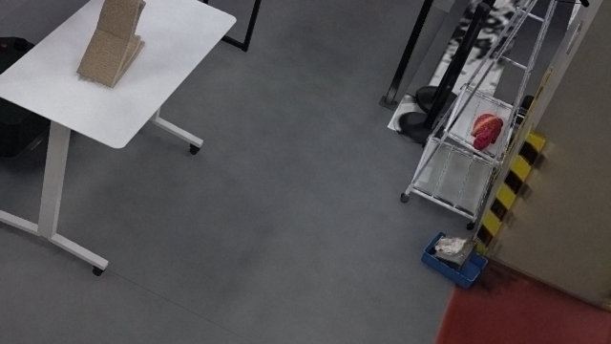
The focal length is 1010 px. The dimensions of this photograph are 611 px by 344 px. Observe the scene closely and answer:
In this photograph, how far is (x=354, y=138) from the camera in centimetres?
569.4

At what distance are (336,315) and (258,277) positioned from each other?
15.83 inches

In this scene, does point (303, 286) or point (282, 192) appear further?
point (282, 192)

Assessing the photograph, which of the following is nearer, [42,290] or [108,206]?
[42,290]

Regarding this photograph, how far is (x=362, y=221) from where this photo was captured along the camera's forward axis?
517.4 centimetres

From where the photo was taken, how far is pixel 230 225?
4.878 metres

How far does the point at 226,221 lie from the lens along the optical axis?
489.6 centimetres

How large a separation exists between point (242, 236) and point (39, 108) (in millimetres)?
1308

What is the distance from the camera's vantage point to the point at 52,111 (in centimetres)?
392.5

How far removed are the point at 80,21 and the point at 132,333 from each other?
54.10 inches

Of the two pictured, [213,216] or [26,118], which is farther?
[213,216]

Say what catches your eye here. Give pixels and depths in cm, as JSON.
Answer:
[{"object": "snack bag", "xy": [480, 139], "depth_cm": 506.5}, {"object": "blue bin", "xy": [429, 253], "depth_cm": 505.5}, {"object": "long beige towel", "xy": [118, 22], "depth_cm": 409.4}, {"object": "rack", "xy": [456, 127], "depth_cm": 520.3}]

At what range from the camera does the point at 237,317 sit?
445.2 cm

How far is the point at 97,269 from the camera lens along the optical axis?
14.383 feet

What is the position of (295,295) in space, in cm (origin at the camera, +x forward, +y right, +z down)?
(465.0, -4.6, 57.0)

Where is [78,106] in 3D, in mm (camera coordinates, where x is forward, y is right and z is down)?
(3988, -897, -259)

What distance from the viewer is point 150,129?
5.255m

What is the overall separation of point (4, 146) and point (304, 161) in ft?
5.215
